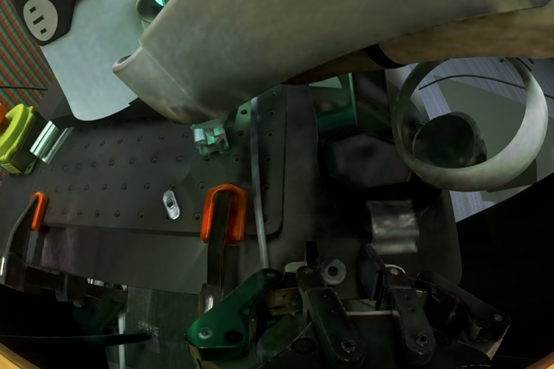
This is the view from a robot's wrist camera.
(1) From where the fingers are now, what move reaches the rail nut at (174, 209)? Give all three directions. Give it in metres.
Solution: 0.119 m left; 0.029 m up; 0.014 m forward
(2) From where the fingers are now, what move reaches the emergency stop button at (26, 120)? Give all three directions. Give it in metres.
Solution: 0.373 m left; 0.143 m up; 0.047 m forward
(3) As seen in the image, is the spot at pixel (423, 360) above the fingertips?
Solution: no
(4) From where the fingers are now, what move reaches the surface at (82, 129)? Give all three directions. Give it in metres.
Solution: 0.278 m left; 0.112 m up; 0.076 m forward
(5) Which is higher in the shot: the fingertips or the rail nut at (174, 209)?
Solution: the rail nut at (174, 209)
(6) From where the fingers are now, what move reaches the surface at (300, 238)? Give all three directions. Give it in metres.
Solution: 0.025 m left; 0.006 m up; 0.019 m forward
